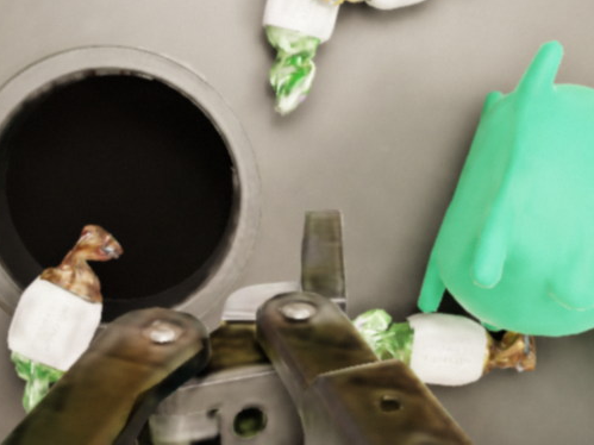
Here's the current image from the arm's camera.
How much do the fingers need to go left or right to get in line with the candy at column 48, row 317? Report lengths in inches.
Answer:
4.0 in to the left.
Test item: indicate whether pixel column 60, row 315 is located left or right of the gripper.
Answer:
Left.
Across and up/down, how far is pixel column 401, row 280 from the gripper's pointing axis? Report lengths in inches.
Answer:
0.2 in to the left and 1.8 in down.
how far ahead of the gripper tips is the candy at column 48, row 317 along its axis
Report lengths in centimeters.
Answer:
About 4.9 cm.
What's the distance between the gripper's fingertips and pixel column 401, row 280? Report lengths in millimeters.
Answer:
About 90 mm.
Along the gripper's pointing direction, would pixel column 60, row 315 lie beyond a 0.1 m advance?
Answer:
No.
